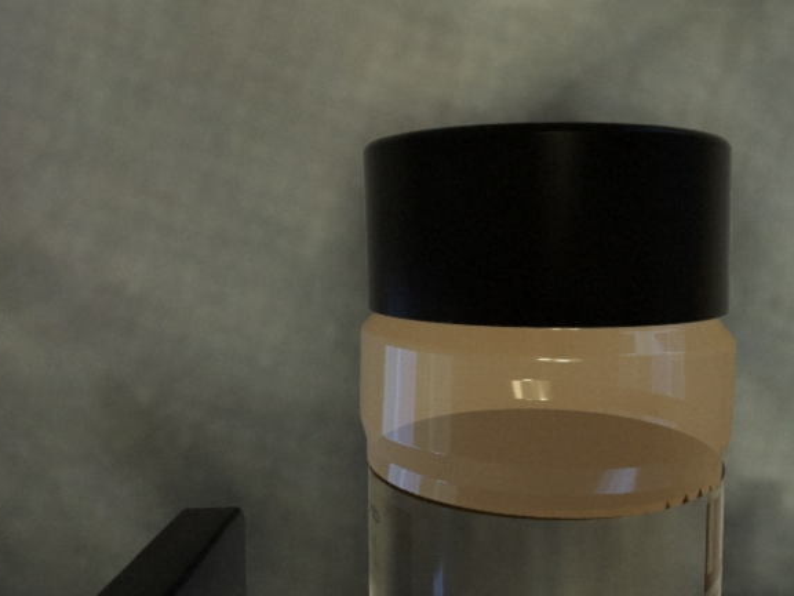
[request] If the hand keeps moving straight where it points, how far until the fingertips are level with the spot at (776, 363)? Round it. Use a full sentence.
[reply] Counting only the direction the gripper points, the spot at (776, 363) is ahead of the jaw tips by 2 cm.
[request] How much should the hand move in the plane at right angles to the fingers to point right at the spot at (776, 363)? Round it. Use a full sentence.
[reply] The planar move that aligns the end effector with the spot at (776, 363) is 4 cm to the right and 2 cm up.
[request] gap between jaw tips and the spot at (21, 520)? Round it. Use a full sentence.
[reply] Distance from the claw tips to the spot at (21, 520) is estimated at 8 cm.
